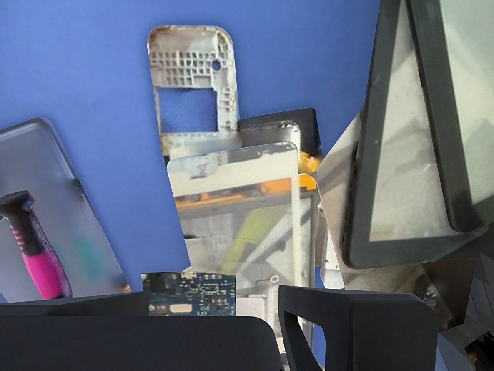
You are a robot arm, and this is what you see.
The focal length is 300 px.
**Question:** Does pointing the jaws straight at the white phone housing require an upward or a downward shift in the gripper camera image?
**Answer:** up

**Question:** Estimate depth: the tablet touch screen at pixel (391, 214). Answer in inches. Just the number.
**Answer:** 6.5

**Question:** Is the gap between the fingertips and point (413, 285) smaller than 7.6 inches? Answer yes or no.
**Answer:** yes

**Question:** What is the forward (approach-axis) distance from the jaw tips to the white phone housing? Answer in inches. Just the number.
**Answer:** 1.0

**Question:** What is the two-direction offset between the gripper axis and the tablet touch screen at pixel (391, 214)? Answer in inches.
**Answer:** right by 3.8 / up by 1.5

